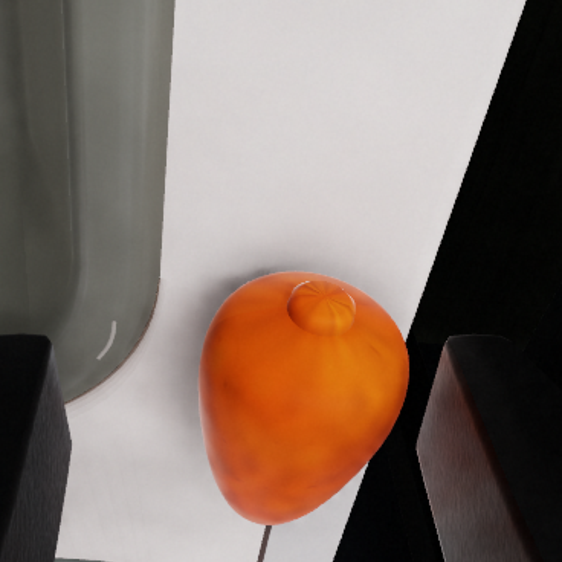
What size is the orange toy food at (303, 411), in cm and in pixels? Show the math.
Actual span ≈ 4.0 cm
Opposite edges: (303, 272), (303, 516)
Span in the image = 516 - 272 = 244 px
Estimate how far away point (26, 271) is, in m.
0.132
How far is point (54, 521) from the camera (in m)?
0.092
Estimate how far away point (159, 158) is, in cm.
10.0
